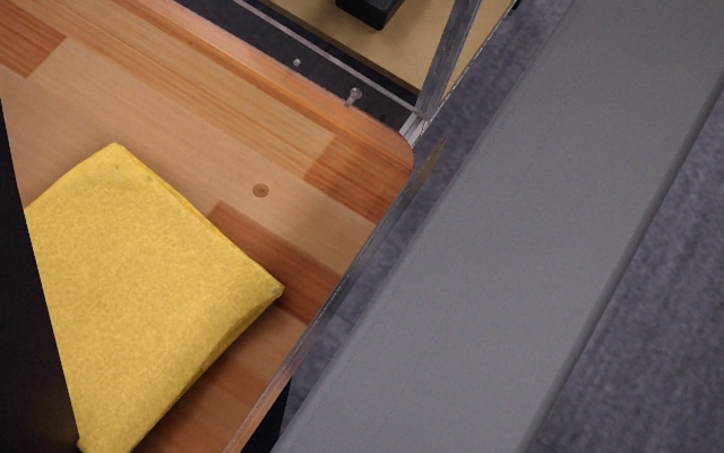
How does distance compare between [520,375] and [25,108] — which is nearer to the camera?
[520,375]

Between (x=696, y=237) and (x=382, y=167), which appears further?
(x=696, y=237)

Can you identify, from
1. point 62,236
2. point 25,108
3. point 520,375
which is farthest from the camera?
point 25,108

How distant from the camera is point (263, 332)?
48.5cm

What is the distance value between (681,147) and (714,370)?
3.232 ft

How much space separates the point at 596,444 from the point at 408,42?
0.457 meters

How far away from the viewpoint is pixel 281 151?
528 millimetres

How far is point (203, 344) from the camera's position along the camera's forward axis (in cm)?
47.0

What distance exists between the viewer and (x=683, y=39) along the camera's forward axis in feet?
0.943

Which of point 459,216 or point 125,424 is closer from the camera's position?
point 459,216

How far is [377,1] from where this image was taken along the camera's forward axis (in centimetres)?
118.8

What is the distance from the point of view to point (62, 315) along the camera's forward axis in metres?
0.465

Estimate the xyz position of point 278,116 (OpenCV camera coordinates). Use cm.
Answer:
(-3.9, -5.2, 53.6)

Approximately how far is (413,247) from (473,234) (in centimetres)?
1.4

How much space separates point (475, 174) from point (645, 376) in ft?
3.196

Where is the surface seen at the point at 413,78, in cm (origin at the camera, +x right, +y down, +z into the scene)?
(5.4, -15.4, 119.5)

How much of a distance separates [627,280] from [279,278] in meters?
0.800

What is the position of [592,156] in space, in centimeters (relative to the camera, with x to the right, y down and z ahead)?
(5.3, -1.6, 26.6)

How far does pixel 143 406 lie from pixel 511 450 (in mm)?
253

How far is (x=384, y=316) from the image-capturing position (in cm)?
23.8

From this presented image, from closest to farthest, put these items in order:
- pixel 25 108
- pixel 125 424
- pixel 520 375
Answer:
pixel 520 375 → pixel 125 424 → pixel 25 108

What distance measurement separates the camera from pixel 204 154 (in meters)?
0.520

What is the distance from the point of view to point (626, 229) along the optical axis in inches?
10.17
